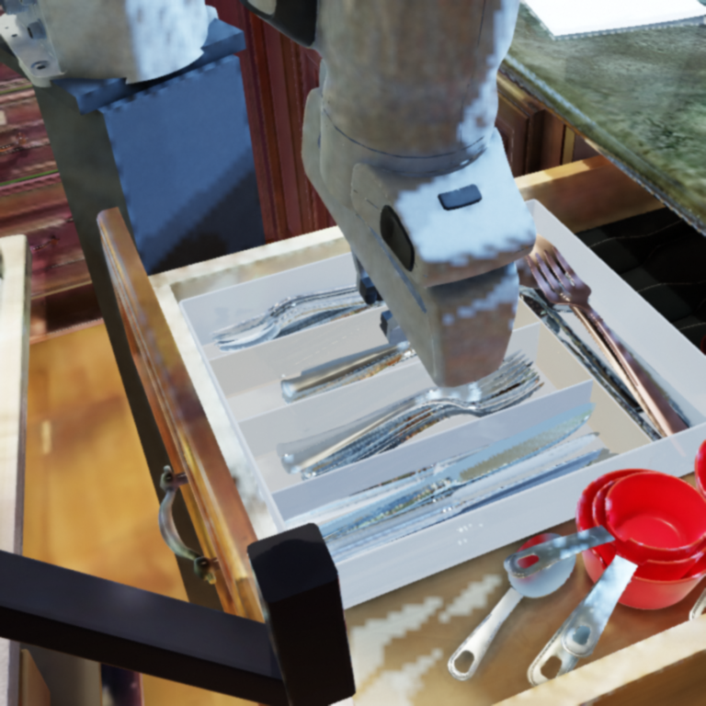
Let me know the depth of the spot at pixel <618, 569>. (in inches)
Depth: 21.7 inches.
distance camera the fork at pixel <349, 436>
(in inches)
26.2 inches or so.
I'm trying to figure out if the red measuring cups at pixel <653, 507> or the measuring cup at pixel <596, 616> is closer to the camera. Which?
The measuring cup is nearer.
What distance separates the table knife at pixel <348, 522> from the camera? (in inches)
Roughly 24.3 inches.
